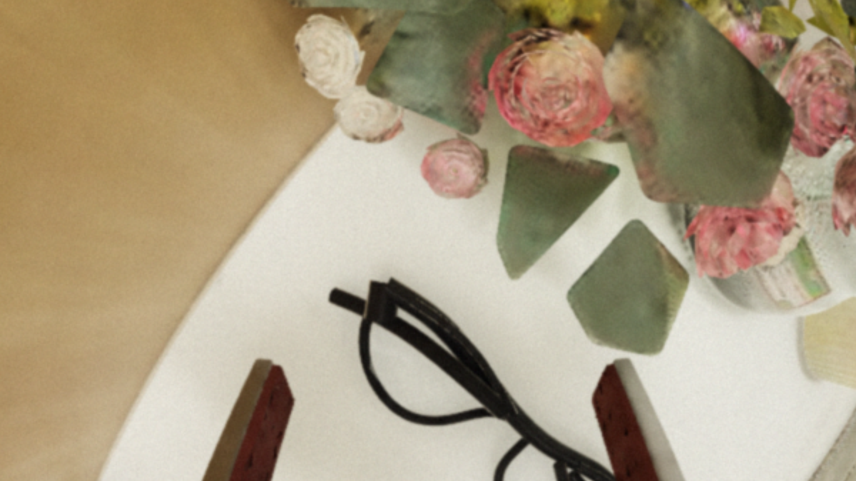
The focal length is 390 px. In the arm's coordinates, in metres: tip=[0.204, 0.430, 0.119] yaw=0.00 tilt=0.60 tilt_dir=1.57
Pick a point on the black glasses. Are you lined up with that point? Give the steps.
Black glasses: at (393, 367)
Where the gripper would land if lowered vertically: (443, 365)
Error right in the picture ≈ -0.017 m
Error up in the picture ≈ -0.001 m
Picture right, in the arm's axes = (cos(yaw), sin(yaw)) = (cos(0.00), sin(0.00)) = (1.000, 0.000)
Picture up, in the arm's axes = (-sin(yaw), cos(yaw)) = (0.000, 1.000)
Move = error right × picture right + error up × picture up = -0.017 × (1.000, 0.000) + (-0.001) × (0.000, 1.000) = (-0.017, -0.001) m
Goal = tip + move = (0.204, 0.430) + (-0.017, -0.001) = (0.187, 0.429) m
Length of the move = √((-0.017)² + (-0.001)²) = 0.017 m
Lined up (within 0.02 m)? 0.017 < 0.02, so yes
